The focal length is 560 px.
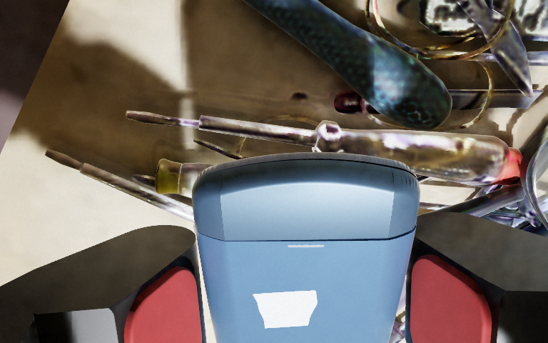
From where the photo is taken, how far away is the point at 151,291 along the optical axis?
14.0 centimetres

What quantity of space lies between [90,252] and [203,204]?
0.146ft

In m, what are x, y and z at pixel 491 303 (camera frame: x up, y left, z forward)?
(-0.031, -0.052, 0.133)

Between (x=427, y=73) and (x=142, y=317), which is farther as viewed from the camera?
(x=427, y=73)

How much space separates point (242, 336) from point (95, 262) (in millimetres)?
53

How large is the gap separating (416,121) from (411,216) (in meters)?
0.055

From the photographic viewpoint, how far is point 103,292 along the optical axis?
0.137 m

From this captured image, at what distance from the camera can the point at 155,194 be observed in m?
0.219

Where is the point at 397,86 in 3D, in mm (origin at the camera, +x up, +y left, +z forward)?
(27, -40, 179)

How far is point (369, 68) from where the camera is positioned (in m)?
0.177

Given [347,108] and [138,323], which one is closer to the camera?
[138,323]

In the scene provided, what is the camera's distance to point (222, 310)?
168 millimetres

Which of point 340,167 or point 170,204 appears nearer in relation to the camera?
point 340,167

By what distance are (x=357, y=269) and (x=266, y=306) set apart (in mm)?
31

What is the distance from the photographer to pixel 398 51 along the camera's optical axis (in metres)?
0.181

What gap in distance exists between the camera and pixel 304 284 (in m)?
0.155

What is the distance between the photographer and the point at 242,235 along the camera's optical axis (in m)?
0.141
